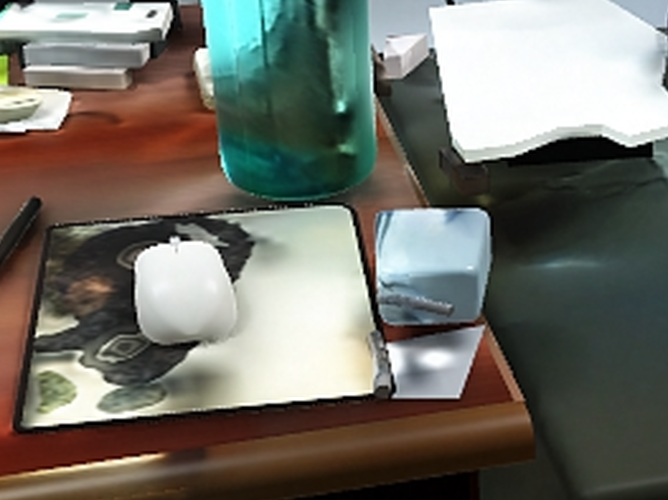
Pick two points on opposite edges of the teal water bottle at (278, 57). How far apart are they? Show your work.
Physical span ~ 10.9 cm
Edges: (208, 62), (370, 52)
Span in the image = sqrt((370 - 208)**2 + (62 - 52)**2) = 162 px
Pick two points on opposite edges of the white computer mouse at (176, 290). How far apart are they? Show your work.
Physical span ~ 5.6 cm
Edges: (134, 297), (230, 283)
Span in the image = sqrt((230 - 134)**2 + (297 - 283)**2) = 97 px
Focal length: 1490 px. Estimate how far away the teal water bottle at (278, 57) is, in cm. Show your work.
Distance = focal length * physical span / span in the image = 1490 * 10.9 / 162 = 100.3 cm
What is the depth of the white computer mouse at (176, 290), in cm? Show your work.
Distance = focal length * physical span / span in the image = 1490 * 5.6 / 97 = 86.0 cm
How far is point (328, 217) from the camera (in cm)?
101.3
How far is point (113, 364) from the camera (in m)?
0.863
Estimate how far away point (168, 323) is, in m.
0.871
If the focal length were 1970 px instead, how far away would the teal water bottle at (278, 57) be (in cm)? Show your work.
Distance = focal length * physical span / span in the image = 1970 * 10.9 / 162 = 132.5 cm
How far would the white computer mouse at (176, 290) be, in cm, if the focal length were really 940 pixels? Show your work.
Distance = focal length * physical span / span in the image = 940 * 5.6 / 97 = 54.3 cm
